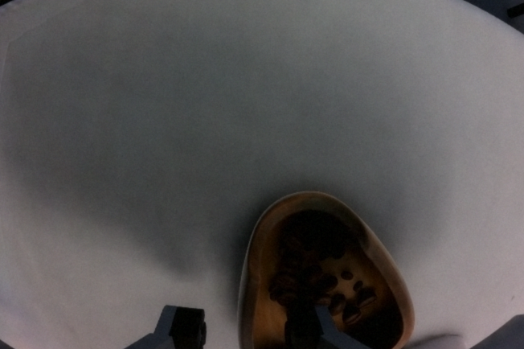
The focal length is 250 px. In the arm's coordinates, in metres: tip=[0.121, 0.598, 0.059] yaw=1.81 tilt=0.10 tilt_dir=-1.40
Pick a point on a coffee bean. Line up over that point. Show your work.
Coffee bean: at (292, 257)
Where the gripper would land: (248, 300)
Gap right in the image ~ 0.017 m
Gap up in the image ~ 0.026 m
Image right, in the arm's axes = (cos(yaw), sin(yaw)) = (cos(1.81), sin(1.81)) = (-0.237, 0.972)
Image up, in the arm's axes = (-sin(yaw), cos(yaw)) = (-0.972, -0.237)
Move = gap right * image right + gap up * image up = 0.017 * (-0.237, 0.972) + 0.026 * (-0.972, -0.237) = (-0.029, 0.010) m
Target = tip + move = (0.121, 0.598) + (-0.029, 0.010) = (0.092, 0.608) m
Distance to move = sqrt((-0.029)**2 + 0.010**2) = 0.031 m
Lined up before moving (within 0.02 m)? 0.031 >= 0.02, so no
